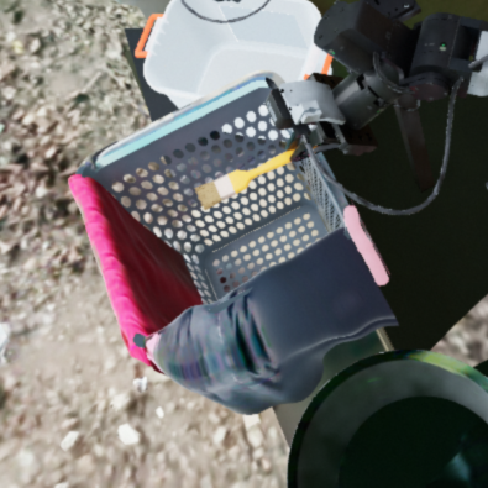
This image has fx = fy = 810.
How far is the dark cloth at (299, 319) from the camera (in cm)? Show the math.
Real size ~ 30.5 cm
Opposite edges: (189, 390), (385, 264)
Apparent size = sqrt((385 - 189)**2 + (390 - 264)**2) = 233 px
Depth = focal length * real size / apparent size = 810 * 30.5 / 233 = 106.0 cm
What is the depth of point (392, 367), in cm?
118.4
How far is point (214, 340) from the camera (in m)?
1.05
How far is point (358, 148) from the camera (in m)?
0.95
